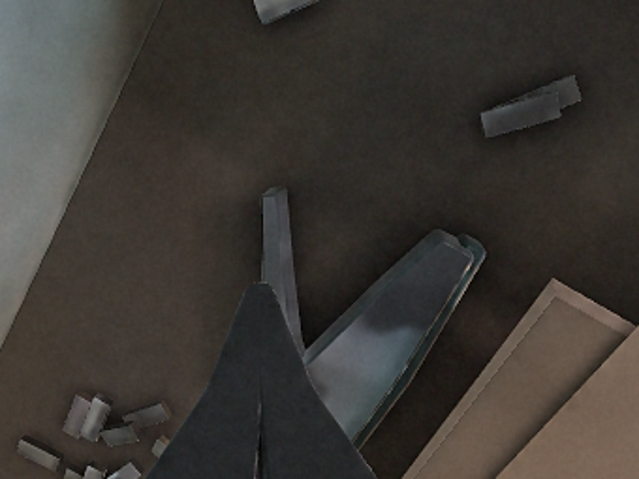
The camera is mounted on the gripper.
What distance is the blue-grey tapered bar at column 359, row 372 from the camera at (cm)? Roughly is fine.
22
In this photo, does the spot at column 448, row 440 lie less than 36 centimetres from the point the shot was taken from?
yes
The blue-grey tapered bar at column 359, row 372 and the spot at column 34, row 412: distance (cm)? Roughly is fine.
18
